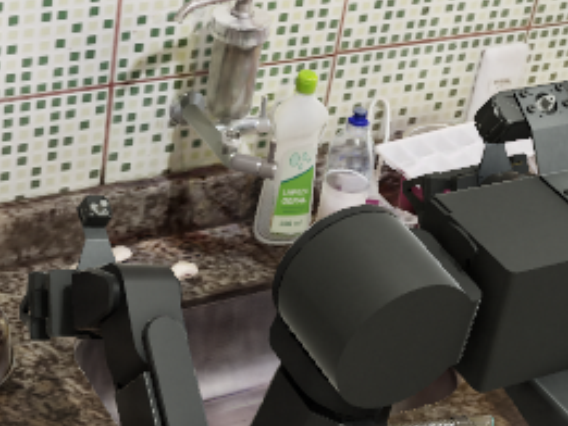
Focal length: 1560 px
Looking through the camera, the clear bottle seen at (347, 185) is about 1.9 m away.
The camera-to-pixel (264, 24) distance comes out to 1.8 m.
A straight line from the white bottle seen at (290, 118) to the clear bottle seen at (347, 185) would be 0.1 m long.
